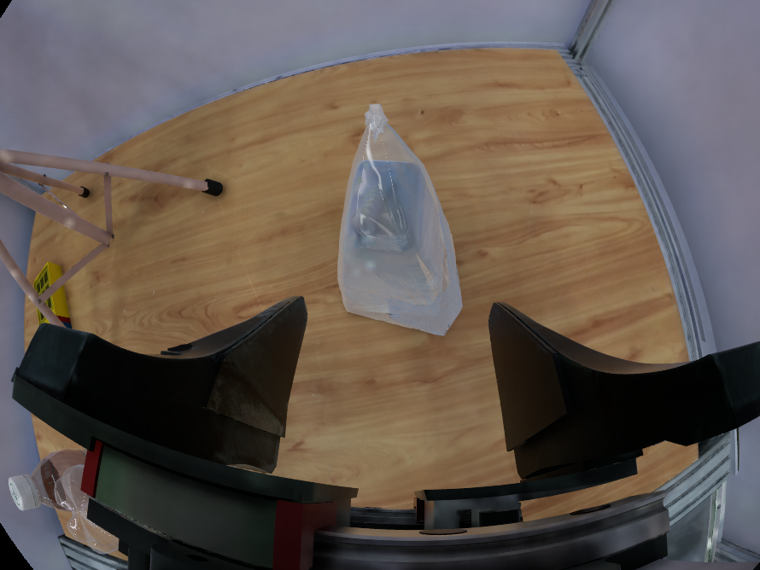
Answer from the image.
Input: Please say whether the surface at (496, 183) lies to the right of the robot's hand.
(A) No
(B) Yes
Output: B
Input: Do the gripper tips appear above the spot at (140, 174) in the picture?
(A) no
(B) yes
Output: A
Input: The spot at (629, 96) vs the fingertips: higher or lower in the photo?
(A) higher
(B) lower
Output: A
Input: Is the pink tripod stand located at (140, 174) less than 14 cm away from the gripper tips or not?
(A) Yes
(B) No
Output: B
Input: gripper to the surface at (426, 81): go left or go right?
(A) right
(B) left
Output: A
